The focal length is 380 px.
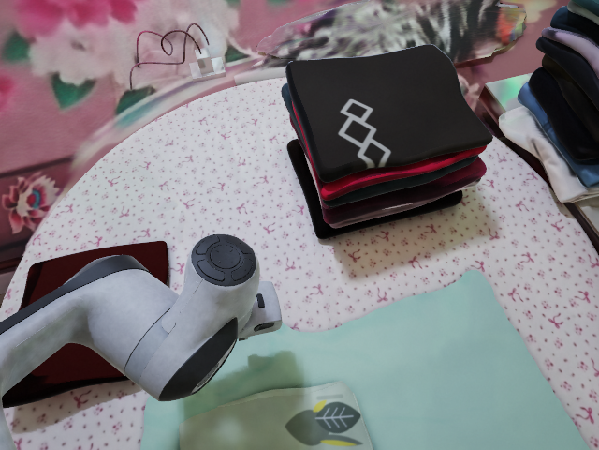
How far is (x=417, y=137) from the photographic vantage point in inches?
26.16

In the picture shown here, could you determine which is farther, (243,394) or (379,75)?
(379,75)

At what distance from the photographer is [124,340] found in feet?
1.229

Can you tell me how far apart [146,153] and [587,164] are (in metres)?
0.981

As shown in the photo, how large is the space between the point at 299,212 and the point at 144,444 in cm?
51.9

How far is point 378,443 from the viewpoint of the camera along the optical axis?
0.628 m

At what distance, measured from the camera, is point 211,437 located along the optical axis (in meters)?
0.625

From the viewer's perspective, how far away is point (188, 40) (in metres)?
1.273

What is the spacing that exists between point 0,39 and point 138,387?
4.340ft

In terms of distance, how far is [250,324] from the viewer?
0.513m

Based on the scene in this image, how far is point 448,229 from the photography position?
32.62 inches

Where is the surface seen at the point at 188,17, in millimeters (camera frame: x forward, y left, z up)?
(1341, 389, 726)

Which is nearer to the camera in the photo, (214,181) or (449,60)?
(449,60)

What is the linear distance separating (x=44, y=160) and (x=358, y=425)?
1.006 meters

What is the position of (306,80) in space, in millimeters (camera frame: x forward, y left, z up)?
(694, -13, 262)

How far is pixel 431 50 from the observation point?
741 millimetres

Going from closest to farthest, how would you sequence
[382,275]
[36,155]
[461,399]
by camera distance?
[461,399]
[382,275]
[36,155]
